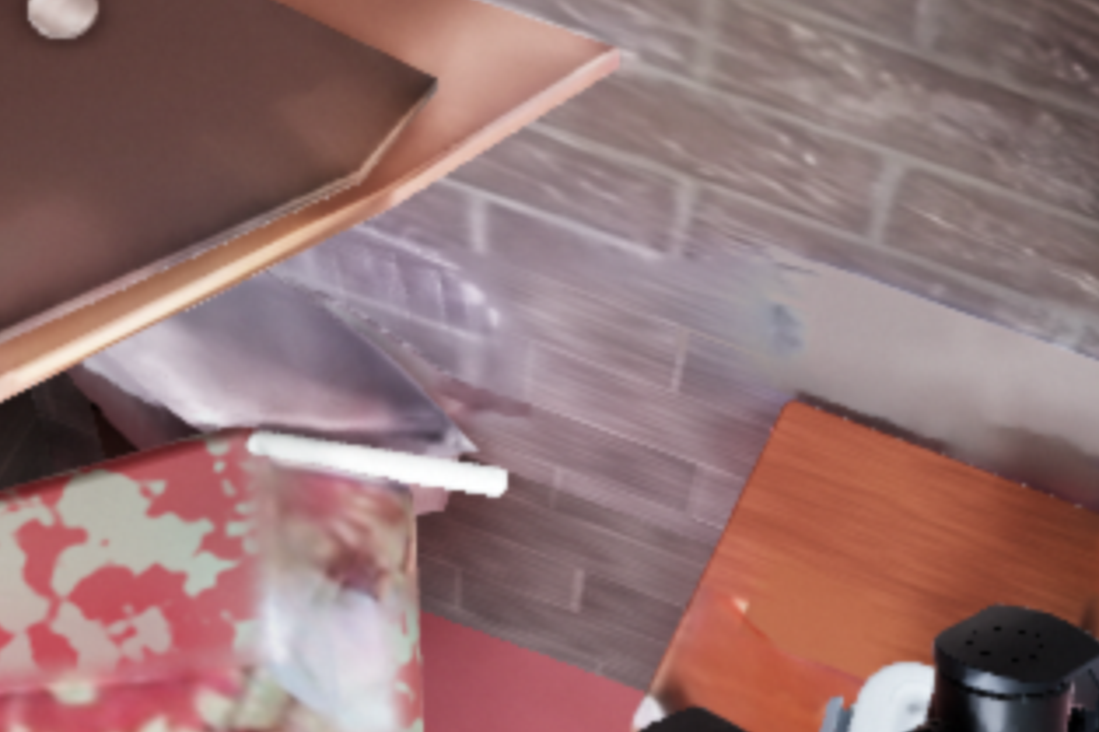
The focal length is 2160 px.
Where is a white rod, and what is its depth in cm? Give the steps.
Pixel: (264, 439)
Edge pixels: (248, 442), (507, 483)
Size in pixels = √((507 - 248)² + (483 - 442)²) = 262 px
True size ≈ 22.5 cm
Depth = focal length · true size / size in pixels = 2160 · 22.5 / 262 = 185.5 cm
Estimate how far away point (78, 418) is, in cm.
231.0
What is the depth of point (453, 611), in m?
2.410
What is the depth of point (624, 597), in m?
2.238
